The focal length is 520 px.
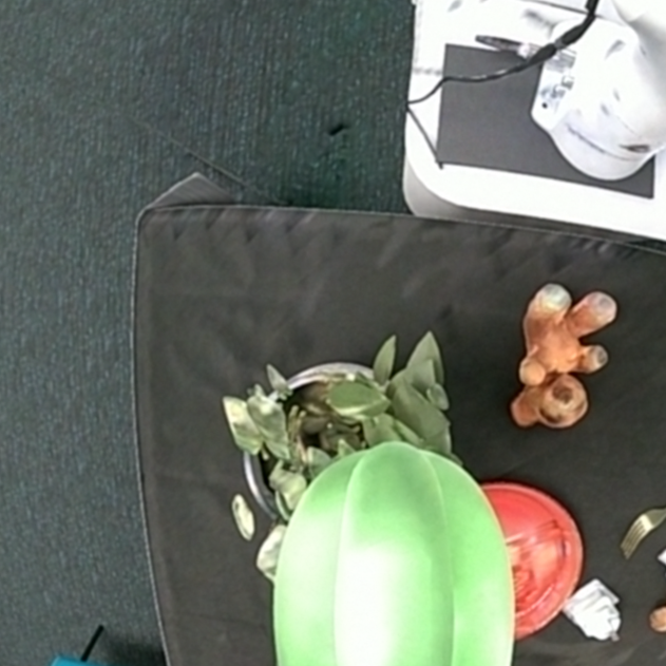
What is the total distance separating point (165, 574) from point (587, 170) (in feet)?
2.263

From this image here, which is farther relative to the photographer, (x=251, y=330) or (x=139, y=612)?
(x=139, y=612)

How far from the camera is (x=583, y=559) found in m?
0.475

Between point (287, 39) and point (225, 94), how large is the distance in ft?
0.583

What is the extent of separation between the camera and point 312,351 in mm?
486

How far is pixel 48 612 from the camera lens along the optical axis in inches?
46.69

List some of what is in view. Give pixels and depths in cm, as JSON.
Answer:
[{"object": "light green lobed container", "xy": [405, 593], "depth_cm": 7.0}, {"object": "orange brown plush toy", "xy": [549, 403], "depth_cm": 42.3}, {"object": "gold fork", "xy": [658, 515], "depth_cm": 45.8}]

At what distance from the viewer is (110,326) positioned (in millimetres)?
1094

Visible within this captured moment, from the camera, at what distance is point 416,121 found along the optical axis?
0.583 metres

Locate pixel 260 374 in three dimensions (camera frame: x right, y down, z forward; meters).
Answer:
(-0.070, 0.038, 0.492)

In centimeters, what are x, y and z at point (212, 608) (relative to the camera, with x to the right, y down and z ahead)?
(-14.5, 30.4, 51.9)

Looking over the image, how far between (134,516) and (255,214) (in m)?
0.930

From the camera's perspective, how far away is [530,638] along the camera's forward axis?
0.487 meters

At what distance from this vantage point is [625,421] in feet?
1.510

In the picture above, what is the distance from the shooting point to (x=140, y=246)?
1.625ft

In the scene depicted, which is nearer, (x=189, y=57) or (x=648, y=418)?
(x=648, y=418)

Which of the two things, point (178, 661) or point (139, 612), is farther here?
point (139, 612)

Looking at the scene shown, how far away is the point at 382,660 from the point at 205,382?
451 millimetres
